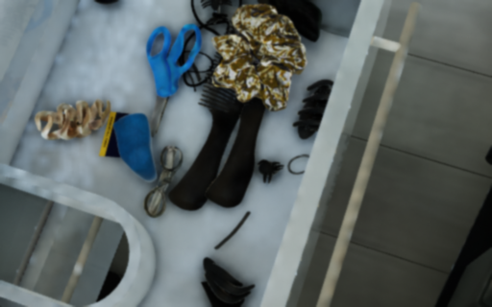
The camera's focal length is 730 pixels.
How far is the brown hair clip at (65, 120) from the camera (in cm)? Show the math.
Physical size ≈ 7.6 cm
Opposite edges: (36, 124), (108, 115)
Size in pixels = √((108 − 36)² + (124 − 115)²) = 73 px
Depth = focal length × physical size ÷ size in pixels = 730 × 7.6 ÷ 73 = 76.0 cm
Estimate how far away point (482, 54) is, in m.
1.436
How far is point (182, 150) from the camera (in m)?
0.783
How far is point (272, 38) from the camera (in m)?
0.743
